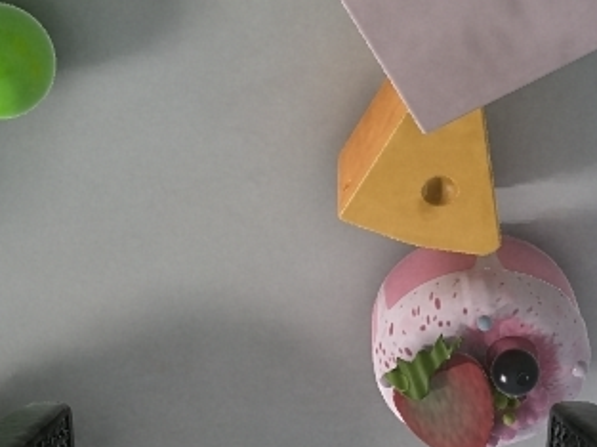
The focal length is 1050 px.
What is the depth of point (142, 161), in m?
0.32
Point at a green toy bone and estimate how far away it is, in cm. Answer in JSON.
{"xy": [12, 75], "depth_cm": 27.1}
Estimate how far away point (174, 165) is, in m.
0.32
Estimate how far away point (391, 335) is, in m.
0.32
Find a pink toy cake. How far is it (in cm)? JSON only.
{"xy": [460, 379], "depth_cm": 30.9}
